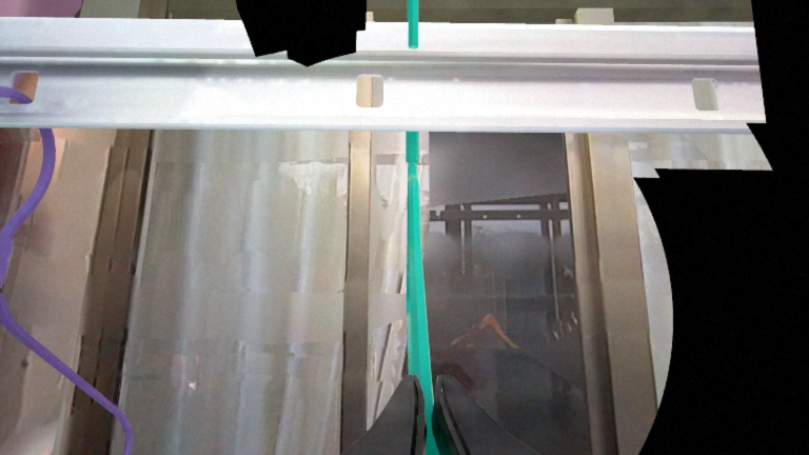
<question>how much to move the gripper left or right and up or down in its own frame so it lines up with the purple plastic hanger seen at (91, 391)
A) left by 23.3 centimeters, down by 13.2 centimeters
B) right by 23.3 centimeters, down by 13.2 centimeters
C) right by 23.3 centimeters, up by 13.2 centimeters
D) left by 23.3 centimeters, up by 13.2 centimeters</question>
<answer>A</answer>
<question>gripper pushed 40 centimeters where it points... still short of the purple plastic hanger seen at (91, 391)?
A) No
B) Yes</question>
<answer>A</answer>
